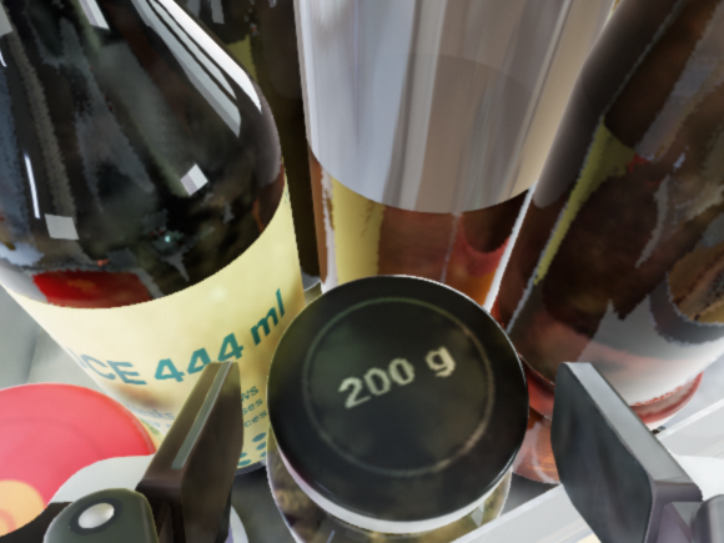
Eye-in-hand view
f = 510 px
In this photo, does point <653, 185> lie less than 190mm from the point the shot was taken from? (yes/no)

Yes

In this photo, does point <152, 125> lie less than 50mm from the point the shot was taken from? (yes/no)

No

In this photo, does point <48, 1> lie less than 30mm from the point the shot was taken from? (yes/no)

No

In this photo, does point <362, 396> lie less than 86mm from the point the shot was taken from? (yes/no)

No

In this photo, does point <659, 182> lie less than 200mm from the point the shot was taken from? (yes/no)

Yes

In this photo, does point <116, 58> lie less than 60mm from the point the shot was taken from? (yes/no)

No

